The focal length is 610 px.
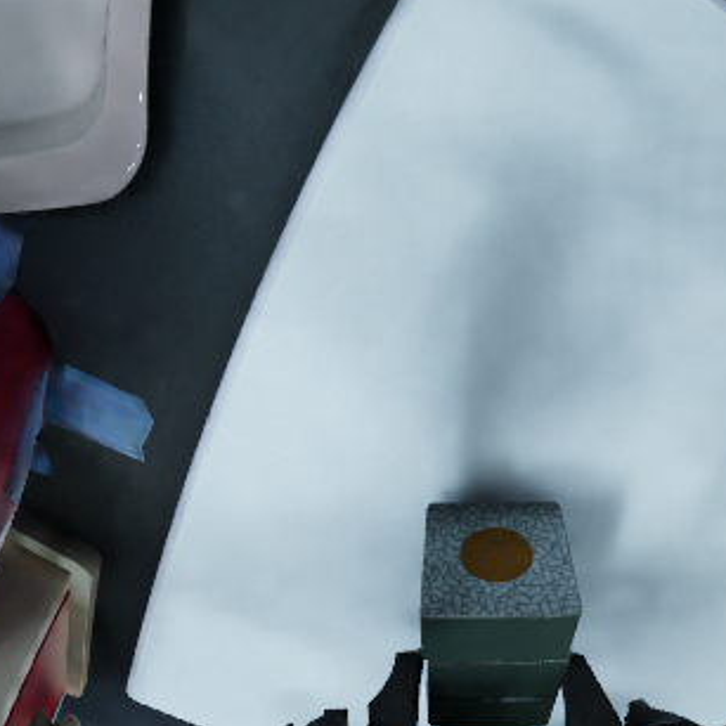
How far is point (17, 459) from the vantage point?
13.7 cm

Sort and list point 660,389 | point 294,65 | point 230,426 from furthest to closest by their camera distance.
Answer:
point 230,426, point 660,389, point 294,65

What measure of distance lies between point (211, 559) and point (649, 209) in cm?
16.3

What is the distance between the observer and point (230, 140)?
0.12 meters

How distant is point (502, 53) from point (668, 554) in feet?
0.49

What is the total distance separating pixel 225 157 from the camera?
125 mm

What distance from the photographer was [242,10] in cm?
10.7

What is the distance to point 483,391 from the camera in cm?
13.9

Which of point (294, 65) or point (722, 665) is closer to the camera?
point (294, 65)

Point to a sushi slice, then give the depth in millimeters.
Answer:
(516, 613), 127 millimeters

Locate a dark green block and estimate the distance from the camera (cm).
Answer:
(443, 684), 14.7 cm

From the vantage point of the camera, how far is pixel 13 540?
199 millimetres

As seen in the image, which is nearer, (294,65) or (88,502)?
(294,65)

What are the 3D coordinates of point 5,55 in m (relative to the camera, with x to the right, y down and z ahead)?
(-0.085, -0.068, 0.113)

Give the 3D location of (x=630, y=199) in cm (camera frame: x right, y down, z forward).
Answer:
(5.2, -3.2, 11.0)

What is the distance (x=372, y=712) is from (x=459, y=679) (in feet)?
0.08

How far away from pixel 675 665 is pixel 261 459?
0.18 metres

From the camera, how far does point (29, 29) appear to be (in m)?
0.11

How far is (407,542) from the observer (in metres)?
0.17
